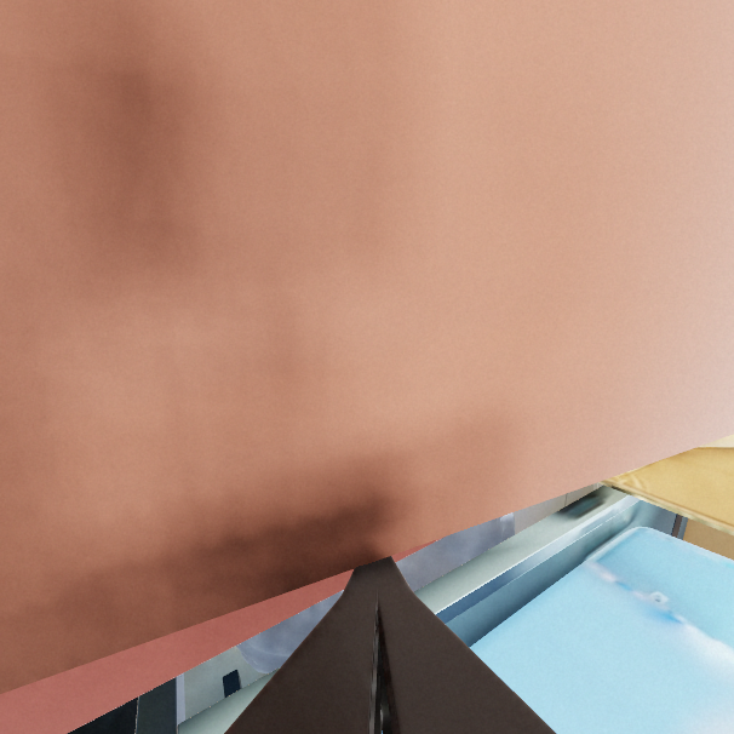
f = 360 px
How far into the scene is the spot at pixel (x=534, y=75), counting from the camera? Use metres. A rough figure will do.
0.07 m
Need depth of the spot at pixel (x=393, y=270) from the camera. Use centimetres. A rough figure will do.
7 cm
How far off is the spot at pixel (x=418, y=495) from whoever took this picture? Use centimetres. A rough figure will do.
9 cm
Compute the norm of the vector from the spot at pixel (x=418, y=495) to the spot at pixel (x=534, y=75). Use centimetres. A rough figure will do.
9 cm
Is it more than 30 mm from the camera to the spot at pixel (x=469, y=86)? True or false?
true
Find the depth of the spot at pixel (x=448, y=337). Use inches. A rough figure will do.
3 in
